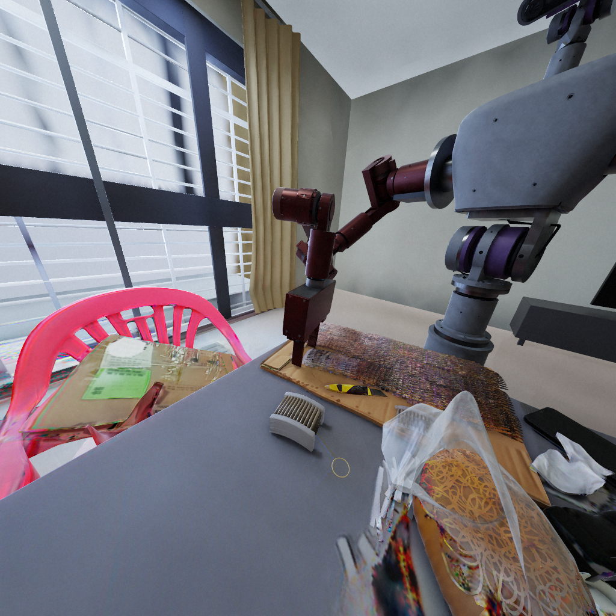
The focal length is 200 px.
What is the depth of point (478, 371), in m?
0.420
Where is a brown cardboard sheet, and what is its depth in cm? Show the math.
Location: (279, 361)
Endpoints: (273, 353), (396, 414)
Size in pixels = √((396 − 273)² + (414 − 353)²) = 137 px
Actual size ≈ 27.1 cm
Depth = focal length × actual size ÷ size in pixels = 200 × 27.1 ÷ 137 = 39.6 cm
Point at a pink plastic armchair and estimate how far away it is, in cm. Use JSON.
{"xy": [30, 382], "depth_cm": 46.3}
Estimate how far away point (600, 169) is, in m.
0.338
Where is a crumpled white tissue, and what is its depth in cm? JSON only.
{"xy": [587, 483], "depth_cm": 23.8}
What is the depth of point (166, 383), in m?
0.569
